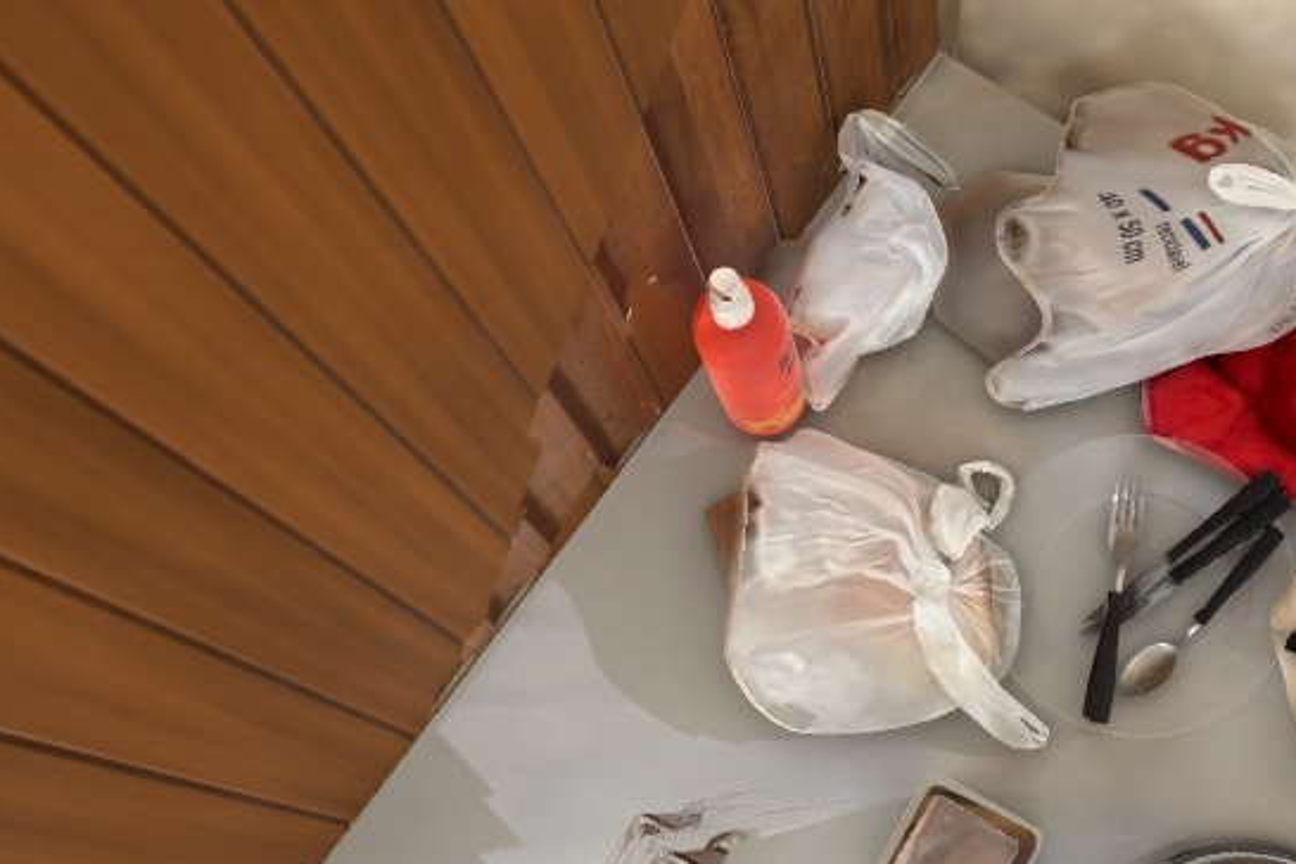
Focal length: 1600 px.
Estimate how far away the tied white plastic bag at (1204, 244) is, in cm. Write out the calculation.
Actual span ≈ 19.9 cm
Opposite edges: (1157, 83), (1236, 351)
Apparent span = √((1236 - 1157)² + (351 - 83)²) = 279 px
Distance = focal length × actual span / apparent span = 1600 × 19.9 / 279 = 114.1 cm
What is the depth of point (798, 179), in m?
1.21
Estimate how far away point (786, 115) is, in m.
1.13
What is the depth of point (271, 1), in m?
0.65
